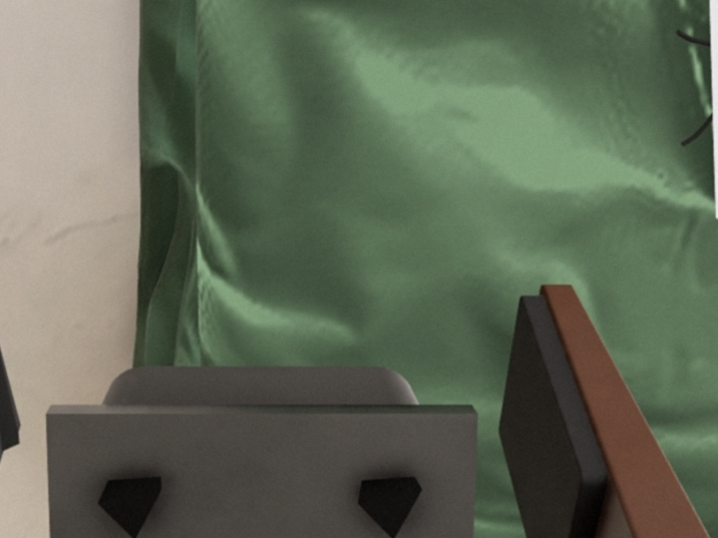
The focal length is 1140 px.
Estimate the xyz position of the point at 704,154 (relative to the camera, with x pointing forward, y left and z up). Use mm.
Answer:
(181, -53, 17)

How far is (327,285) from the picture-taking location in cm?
17.8

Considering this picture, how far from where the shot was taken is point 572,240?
184 mm

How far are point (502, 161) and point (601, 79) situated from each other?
0.060 ft

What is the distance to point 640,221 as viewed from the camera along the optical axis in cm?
18.4

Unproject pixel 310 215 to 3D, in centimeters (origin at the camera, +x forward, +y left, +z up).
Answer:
(17.2, 0.7, 0.8)

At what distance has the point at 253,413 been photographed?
71 millimetres

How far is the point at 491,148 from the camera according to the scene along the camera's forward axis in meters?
0.174

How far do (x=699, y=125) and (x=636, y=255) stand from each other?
0.023 meters

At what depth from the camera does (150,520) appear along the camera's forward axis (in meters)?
0.072

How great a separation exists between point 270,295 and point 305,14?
0.144 feet

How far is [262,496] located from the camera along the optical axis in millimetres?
72

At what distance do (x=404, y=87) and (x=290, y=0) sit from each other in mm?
21

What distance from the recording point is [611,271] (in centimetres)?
18.8

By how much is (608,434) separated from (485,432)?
0.063 m

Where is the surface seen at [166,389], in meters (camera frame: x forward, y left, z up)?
(0.081, 0.014, -0.009)

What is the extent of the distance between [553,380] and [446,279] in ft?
0.138

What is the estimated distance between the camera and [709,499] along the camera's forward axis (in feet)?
0.703
